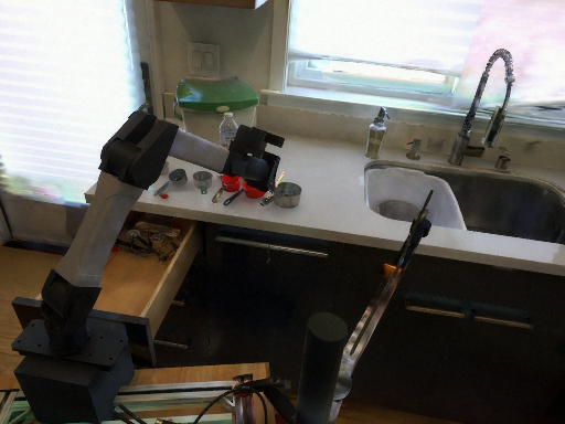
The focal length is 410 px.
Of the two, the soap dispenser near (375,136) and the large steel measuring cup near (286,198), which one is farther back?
the soap dispenser
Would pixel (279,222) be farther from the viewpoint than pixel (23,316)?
yes
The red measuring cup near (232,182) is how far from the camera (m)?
1.32 m
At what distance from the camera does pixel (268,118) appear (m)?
1.67 m
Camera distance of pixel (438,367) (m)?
1.42 m
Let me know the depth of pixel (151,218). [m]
1.39 m
